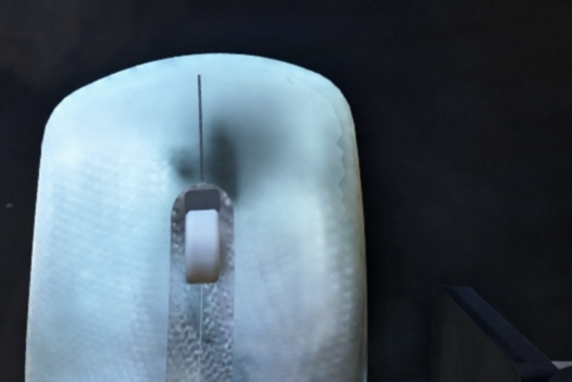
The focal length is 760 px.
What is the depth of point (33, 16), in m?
0.144
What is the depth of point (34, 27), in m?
0.144
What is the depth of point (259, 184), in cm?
12.5
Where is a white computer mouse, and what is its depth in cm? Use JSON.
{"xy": [196, 162], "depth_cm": 12.6}
